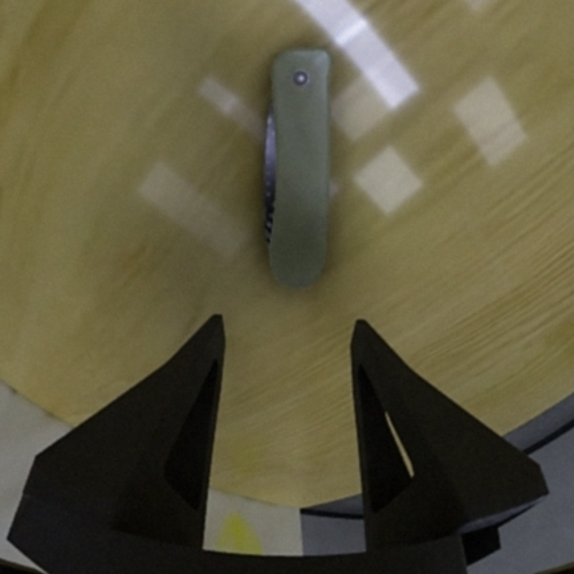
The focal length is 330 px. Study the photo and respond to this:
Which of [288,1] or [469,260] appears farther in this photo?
[469,260]

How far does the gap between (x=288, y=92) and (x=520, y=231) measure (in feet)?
0.43

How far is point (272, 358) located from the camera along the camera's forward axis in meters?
0.20

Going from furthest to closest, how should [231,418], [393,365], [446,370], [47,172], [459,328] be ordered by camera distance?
[231,418]
[446,370]
[459,328]
[47,172]
[393,365]

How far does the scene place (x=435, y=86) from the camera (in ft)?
0.33

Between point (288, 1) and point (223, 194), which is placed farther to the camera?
point (223, 194)

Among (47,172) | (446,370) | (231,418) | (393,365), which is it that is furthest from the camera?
(231,418)

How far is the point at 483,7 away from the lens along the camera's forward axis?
0.249 ft

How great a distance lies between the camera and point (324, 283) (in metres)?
0.16

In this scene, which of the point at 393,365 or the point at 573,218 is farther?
the point at 573,218

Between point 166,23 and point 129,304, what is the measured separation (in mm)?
144

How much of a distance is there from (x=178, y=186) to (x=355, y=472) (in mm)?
355

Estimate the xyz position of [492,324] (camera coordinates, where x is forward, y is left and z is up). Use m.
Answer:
(0.180, -0.128, -0.026)

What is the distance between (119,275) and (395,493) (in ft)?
0.52

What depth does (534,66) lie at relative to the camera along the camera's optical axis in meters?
0.09

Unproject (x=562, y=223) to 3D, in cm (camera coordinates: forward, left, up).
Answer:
(13.3, -14.9, 3.0)

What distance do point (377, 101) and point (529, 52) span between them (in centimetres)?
7.3

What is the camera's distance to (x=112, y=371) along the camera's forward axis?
22.2cm

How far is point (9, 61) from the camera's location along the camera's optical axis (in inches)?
3.44

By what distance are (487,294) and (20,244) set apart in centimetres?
27.3

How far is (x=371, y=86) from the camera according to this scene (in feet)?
0.34

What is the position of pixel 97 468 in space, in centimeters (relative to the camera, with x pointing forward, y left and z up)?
(4.3, 3.1, -3.0)

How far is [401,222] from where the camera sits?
5.44 inches
